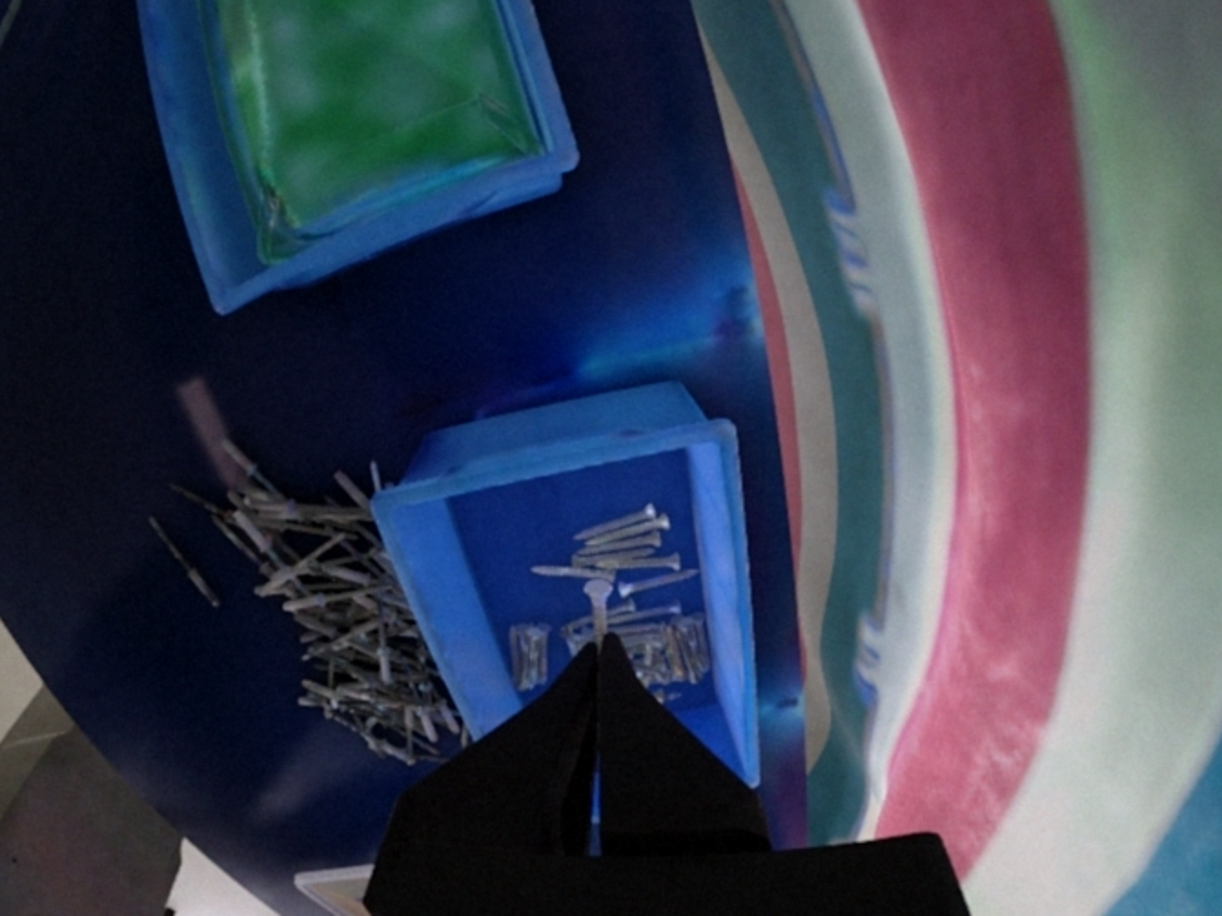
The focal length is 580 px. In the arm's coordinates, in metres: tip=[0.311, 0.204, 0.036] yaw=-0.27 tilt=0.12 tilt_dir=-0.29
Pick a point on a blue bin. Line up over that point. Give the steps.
Blue bin: at (458, 488)
Going straight down, the gripper lands at: (588, 524)
Error right in the image ≈ -0.033 m
Error up in the image ≈ 0.037 m
Image right, in the arm's axes = (cos(yaw), sin(yaw)) = (cos(-0.27), sin(-0.27)) = (0.964, -0.267)
Image up, in the arm's axes = (-sin(yaw), cos(yaw)) = (0.267, 0.964)
Move = error right × image right + error up × image up = -0.033 × (0.964, -0.267) + 0.037 × (0.267, 0.964) = (-0.022, 0.044) m
Goal = tip + move = (0.311, 0.204) + (-0.022, 0.044) = (0.289, 0.248) m
Distance to move = √((-0.022)² + 0.044²) = 0.049 m
Lined up before the move (within 0.02 m)? 0.049 ≥ 0.02, so no
